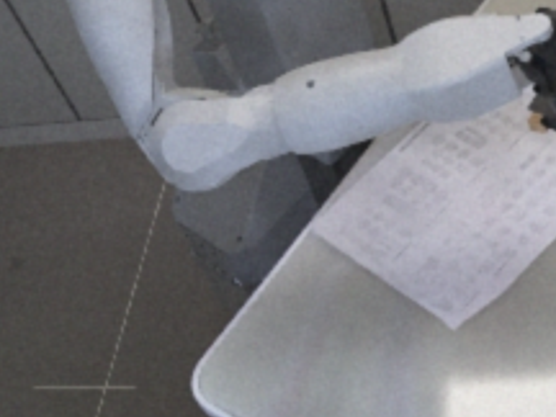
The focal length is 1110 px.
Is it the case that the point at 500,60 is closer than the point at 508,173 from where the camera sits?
Yes

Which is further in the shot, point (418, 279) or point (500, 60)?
point (418, 279)

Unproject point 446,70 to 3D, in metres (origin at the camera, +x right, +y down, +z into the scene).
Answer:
(0.188, -0.153, 1.214)

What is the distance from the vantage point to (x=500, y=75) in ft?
3.979

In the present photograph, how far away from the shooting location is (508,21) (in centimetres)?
120.7

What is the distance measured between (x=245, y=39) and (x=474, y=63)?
590mm

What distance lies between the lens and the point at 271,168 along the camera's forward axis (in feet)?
6.858

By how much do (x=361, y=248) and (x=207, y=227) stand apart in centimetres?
67.0

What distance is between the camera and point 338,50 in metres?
1.759

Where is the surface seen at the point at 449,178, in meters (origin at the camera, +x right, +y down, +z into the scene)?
(0.242, -0.042, 1.553)

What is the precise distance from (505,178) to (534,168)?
1.66 inches

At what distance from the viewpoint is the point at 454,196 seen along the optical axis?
5.023 feet

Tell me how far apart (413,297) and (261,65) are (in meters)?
0.497

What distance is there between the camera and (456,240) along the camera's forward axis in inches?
58.47

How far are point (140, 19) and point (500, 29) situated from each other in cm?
42.3

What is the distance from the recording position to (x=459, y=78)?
1205mm

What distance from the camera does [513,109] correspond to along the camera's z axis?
159.7cm

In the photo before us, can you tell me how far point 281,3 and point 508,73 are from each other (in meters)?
0.502

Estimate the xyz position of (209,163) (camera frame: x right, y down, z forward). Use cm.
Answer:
(-7.9, -5.4, 130.9)

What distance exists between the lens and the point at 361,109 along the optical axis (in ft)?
4.116
